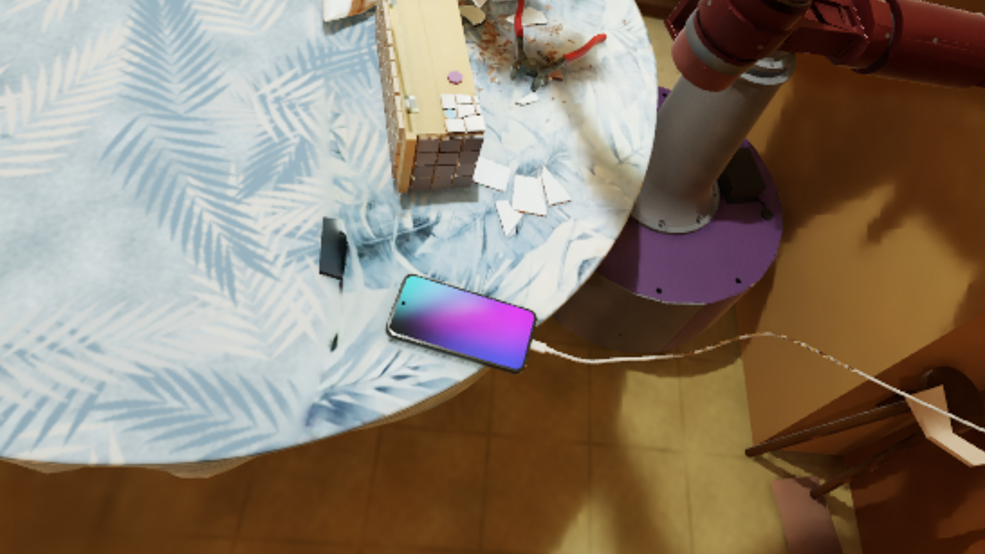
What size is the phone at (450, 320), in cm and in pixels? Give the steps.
Real span ~ 15.4 cm
Edge pixels: (393, 303), (530, 344)
Span in the image = sqrt((530 - 393)**2 + (344 - 303)**2) = 143 px
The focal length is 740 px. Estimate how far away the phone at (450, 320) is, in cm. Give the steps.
Depth = focal length * real span / span in the image = 740 * 15.4 / 143 = 79.7 cm
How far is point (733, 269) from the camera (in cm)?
148.8
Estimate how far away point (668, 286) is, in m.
1.422
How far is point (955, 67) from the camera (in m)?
0.666
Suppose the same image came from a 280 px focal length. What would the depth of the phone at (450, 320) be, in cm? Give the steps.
Depth = focal length * real span / span in the image = 280 * 15.4 / 143 = 30.2 cm
